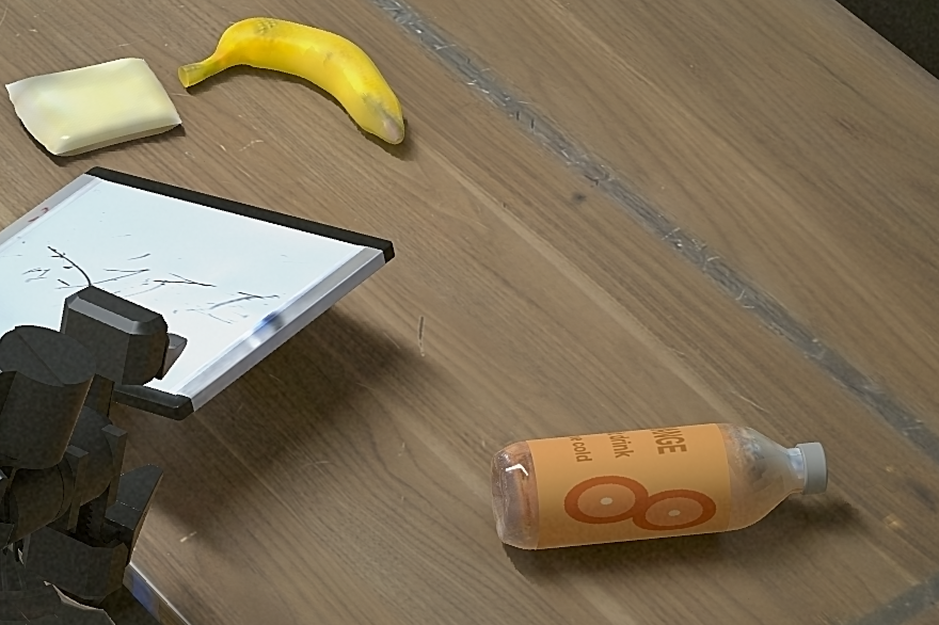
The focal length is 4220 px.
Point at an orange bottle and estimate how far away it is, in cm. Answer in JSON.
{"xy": [531, 509], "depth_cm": 262.7}
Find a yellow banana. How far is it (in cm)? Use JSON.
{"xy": [302, 52], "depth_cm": 298.2}
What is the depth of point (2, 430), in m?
2.378
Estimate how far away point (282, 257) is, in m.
2.751
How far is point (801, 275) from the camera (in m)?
2.871
